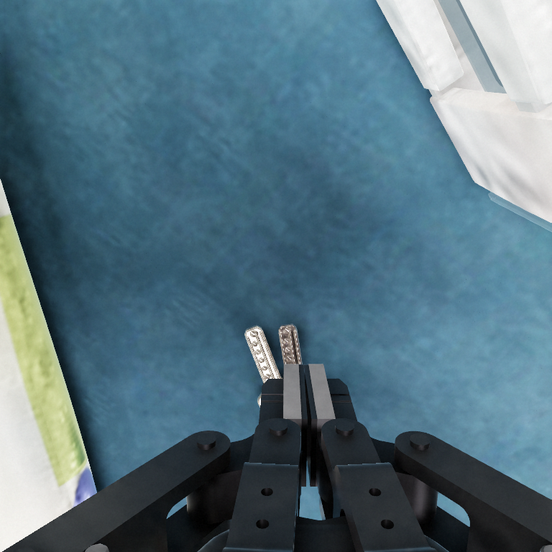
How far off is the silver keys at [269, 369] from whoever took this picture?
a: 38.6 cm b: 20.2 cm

b: 20.2 cm

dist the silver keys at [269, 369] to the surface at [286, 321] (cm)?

2.0 cm

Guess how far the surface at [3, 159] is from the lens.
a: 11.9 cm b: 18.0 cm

b: 18.0 cm

